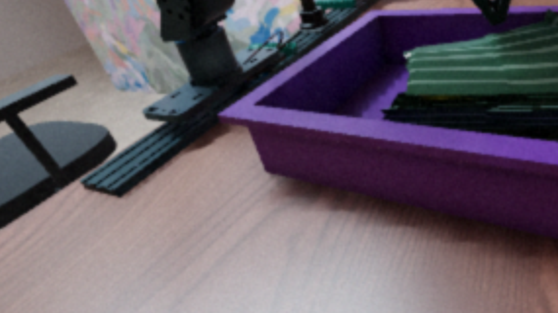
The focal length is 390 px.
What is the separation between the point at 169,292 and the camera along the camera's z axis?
30.9 centimetres

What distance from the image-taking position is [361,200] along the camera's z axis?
12.53 inches

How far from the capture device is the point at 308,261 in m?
0.285

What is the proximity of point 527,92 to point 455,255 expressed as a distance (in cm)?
13.8

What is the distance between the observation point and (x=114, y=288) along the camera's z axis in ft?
1.090

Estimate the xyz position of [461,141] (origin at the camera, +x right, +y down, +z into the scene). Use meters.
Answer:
(0.118, -0.009, 0.223)

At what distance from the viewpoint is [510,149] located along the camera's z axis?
202 mm

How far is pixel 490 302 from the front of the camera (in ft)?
0.677

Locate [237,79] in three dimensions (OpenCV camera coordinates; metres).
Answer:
(-0.037, -0.101, 0.537)

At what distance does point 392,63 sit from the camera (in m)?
0.517

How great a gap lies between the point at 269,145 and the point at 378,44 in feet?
0.803

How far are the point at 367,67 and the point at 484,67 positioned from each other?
201 mm

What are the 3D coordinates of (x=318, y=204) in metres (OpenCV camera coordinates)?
(0.042, 0.041, 0.333)

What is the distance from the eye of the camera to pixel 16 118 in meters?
1.061

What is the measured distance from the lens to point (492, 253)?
0.759 ft
